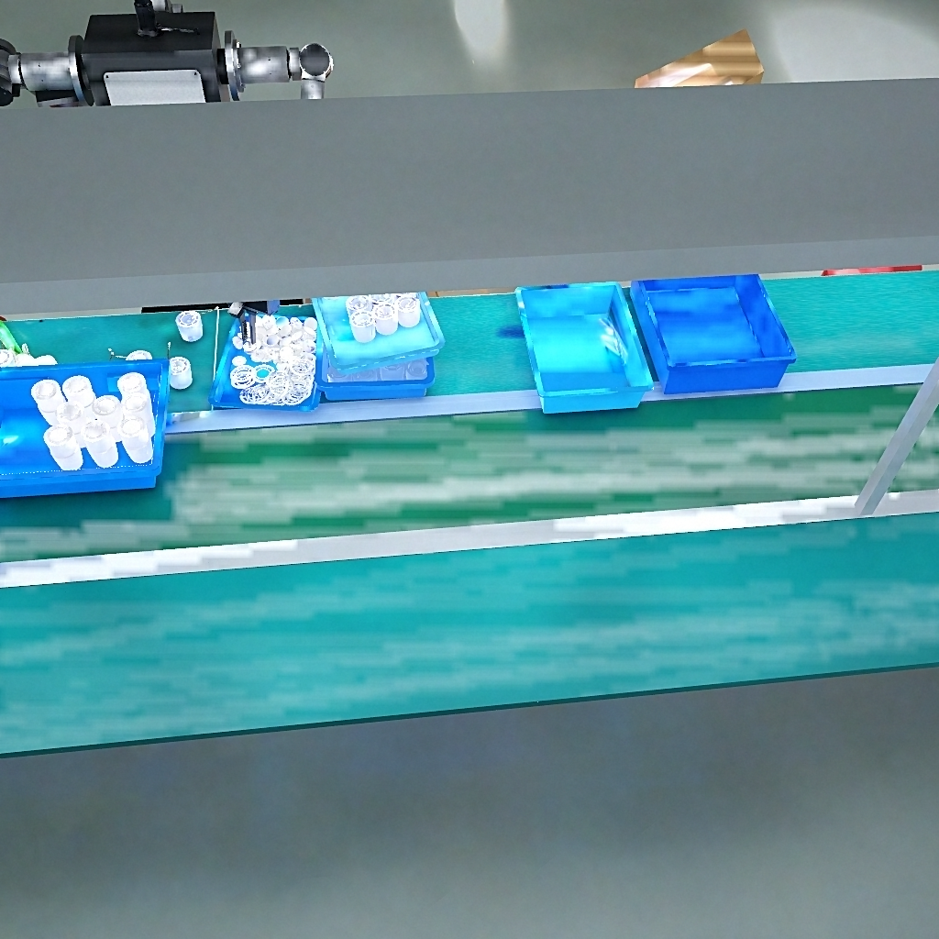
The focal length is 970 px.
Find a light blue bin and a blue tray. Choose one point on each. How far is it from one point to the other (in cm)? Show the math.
Light blue bin: at (581, 325), depth ≈ 246.9 cm
Blue tray: at (322, 363), depth ≈ 225.7 cm
Difference in the image plane ≈ 63.9 cm
Depth difference = 246.9 − 225.7 = 21.2 cm
Total distance = √(difference in the image plane² + depth difference²) = √(63.9² + 21.2²) = 67.3 cm
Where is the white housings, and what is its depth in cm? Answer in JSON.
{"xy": [87, 434], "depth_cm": 206.3}
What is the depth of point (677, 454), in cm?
221.8
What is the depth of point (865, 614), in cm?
196.5
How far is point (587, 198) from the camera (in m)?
1.05
